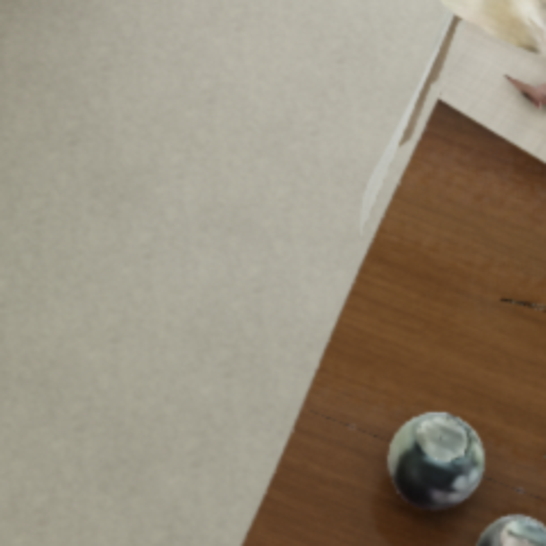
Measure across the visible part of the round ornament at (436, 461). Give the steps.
Actual size: about 6.8 cm
Endpoints: (387, 461), (484, 461)
Size in pixels = 484 - 387 = 97 px
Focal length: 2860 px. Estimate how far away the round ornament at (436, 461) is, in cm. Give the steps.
Depth = focal length * actual size / size in pixels = 2860 * 6.8 / 97 = 200.5 cm
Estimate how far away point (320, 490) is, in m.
2.040
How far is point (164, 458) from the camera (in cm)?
302.0
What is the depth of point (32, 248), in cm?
316.2
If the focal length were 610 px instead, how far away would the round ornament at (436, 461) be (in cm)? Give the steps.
Depth = focal length * actual size / size in pixels = 610 * 6.8 / 97 = 42.8 cm
